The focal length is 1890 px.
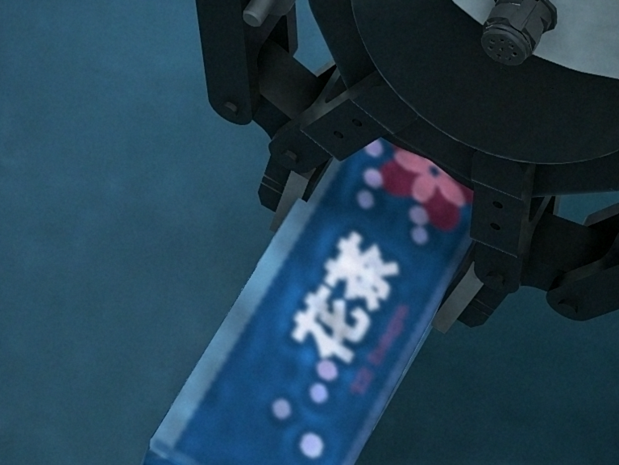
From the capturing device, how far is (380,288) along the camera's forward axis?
472 mm

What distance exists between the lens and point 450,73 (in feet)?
1.172

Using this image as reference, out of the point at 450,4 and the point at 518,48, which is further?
the point at 450,4

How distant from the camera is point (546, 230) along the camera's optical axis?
0.459 meters

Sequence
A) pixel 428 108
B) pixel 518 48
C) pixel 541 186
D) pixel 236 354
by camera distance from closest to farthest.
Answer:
pixel 518 48 → pixel 428 108 → pixel 541 186 → pixel 236 354

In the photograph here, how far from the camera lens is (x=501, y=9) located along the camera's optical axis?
0.315 meters

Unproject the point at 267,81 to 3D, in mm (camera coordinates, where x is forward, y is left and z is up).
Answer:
(456, 10, 36)

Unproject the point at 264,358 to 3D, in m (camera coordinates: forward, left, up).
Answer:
(0.457, 0.011, -0.030)

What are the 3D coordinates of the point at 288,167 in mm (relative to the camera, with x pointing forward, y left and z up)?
(465, 5, 16)

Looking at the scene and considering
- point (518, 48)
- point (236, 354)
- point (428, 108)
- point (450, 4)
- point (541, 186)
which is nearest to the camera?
point (518, 48)

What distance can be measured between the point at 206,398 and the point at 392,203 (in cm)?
7.3

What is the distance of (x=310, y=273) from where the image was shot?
1.538 ft

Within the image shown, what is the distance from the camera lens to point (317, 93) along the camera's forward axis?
46.2 centimetres

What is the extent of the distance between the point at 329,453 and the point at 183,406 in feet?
0.120

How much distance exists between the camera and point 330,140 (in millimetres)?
436

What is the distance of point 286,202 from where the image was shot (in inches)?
18.93

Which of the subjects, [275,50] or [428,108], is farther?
[275,50]

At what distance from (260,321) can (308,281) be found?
17mm

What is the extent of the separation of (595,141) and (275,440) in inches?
4.81

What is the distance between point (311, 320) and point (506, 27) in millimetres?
164

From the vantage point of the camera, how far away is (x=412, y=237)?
0.480m

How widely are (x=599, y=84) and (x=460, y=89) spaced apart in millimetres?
28

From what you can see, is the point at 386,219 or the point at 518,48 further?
the point at 386,219
